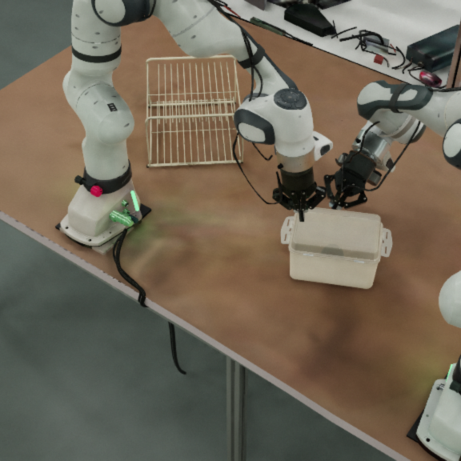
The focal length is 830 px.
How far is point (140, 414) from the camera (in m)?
2.612
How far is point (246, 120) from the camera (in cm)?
179.9
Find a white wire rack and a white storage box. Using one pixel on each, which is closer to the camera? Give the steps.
White wire rack: at (177, 164), depth ≈ 235.3 cm
White storage box: at (323, 230), depth ≈ 198.4 cm
Compare the depths: 198.4 < 235.3
Closer: white storage box
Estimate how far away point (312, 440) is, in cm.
254.4
